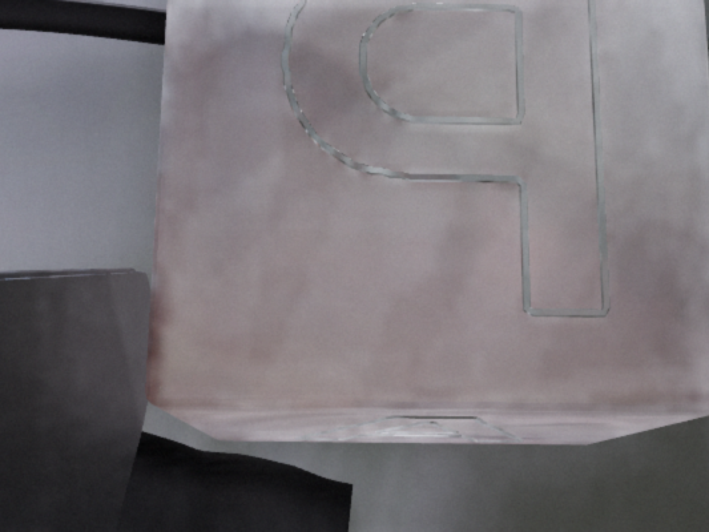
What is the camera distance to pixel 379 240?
0.304 feet

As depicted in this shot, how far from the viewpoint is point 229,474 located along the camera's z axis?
0.138 meters

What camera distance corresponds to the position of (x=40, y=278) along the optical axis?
8.0 cm

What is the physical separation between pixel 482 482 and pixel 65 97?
0.256ft

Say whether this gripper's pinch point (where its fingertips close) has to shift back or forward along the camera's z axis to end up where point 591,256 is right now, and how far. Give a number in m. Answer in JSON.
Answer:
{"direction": "back", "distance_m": 0.028}

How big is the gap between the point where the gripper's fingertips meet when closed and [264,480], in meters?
0.040

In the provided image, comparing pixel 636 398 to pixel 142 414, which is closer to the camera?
pixel 636 398

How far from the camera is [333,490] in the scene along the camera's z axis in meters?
0.139

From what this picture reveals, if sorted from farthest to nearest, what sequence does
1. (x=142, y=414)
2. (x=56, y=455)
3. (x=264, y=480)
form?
(x=264, y=480) > (x=142, y=414) > (x=56, y=455)

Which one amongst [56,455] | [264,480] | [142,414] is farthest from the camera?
[264,480]

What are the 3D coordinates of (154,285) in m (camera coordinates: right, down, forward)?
(-0.018, 0.002, 0.091)

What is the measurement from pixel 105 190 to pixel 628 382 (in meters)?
0.079

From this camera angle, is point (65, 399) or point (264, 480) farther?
point (264, 480)

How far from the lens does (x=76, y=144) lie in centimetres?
14.0

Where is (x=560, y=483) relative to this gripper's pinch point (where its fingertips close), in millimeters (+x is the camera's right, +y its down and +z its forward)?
(15, 26, 21)

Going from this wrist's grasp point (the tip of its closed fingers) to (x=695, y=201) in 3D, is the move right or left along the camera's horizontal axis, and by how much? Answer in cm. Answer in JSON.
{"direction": "right", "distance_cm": 1.8}

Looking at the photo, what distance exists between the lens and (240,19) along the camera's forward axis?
9.7 centimetres

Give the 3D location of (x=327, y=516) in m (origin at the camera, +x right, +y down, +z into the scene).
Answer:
(-0.004, 0.034, 0.138)

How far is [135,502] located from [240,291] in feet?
0.182

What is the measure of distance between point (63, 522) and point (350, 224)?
36 millimetres

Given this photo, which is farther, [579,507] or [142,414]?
[579,507]

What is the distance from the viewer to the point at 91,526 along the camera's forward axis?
9.6cm

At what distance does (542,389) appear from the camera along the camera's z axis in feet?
0.294

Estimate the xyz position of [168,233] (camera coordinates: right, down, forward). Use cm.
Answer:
(-1.7, -0.3, 9.2)

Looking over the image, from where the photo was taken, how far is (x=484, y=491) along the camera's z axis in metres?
0.141

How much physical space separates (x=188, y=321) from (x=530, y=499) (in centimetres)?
6.9
